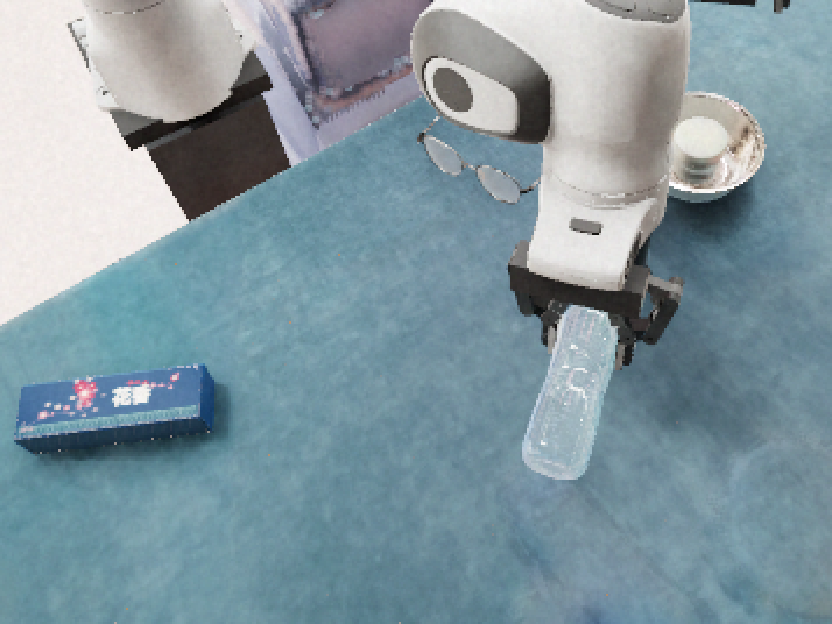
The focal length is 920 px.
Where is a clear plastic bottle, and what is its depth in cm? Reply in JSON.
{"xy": [588, 350], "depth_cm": 74.4}
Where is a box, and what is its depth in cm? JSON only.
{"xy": [129, 420], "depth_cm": 80.3}
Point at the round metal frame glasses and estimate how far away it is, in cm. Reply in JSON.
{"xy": [511, 185], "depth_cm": 92.3}
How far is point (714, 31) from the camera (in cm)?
107.8
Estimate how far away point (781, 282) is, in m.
0.902
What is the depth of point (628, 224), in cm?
59.6
